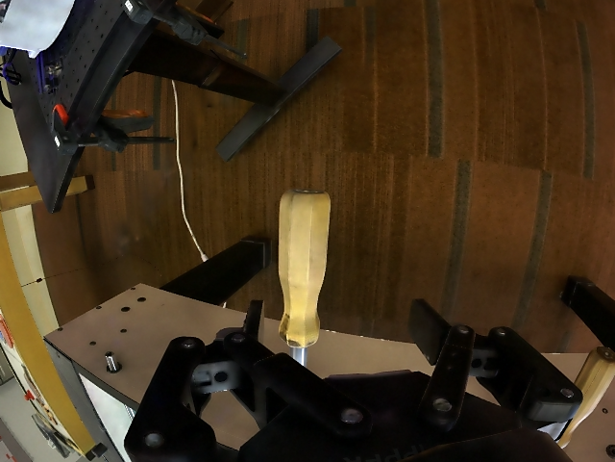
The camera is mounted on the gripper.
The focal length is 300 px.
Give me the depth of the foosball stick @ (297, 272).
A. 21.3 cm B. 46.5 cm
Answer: A
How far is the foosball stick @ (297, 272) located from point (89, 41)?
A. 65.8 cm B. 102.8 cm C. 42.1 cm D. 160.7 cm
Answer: C
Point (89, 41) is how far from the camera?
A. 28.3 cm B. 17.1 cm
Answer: A
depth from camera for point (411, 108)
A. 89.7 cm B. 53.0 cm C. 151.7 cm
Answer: A
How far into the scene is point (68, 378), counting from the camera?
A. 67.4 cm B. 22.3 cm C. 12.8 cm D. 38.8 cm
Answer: D
